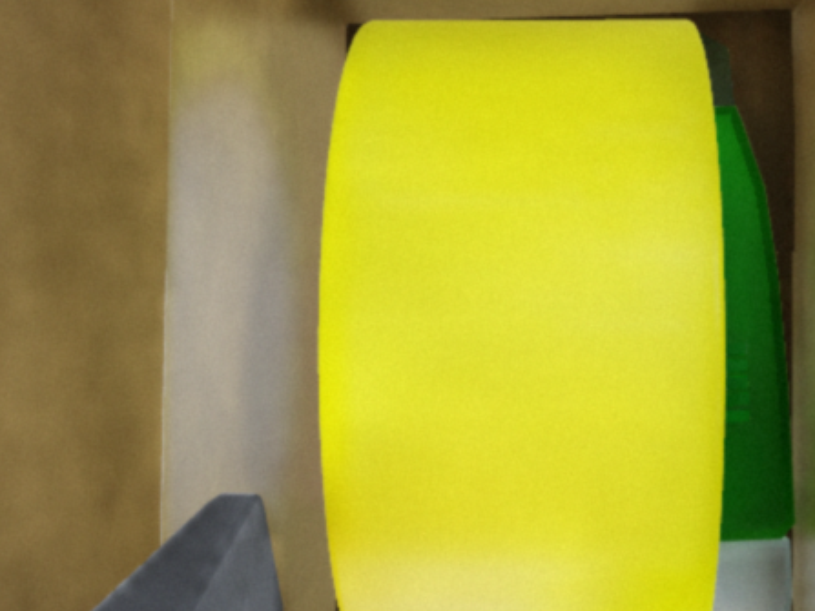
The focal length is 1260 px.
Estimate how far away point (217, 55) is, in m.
0.150
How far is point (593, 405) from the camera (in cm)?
14.2
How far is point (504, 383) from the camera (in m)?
0.142
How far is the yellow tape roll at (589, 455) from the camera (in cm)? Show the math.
Actual span ≈ 4.6 cm
Opposite edges: (319, 346), (725, 346)
Apparent span = 725 − 319 = 406 px
Distance = focal length × actual span ÷ apparent span = 1260 × 4.6 ÷ 406 = 14.3 cm
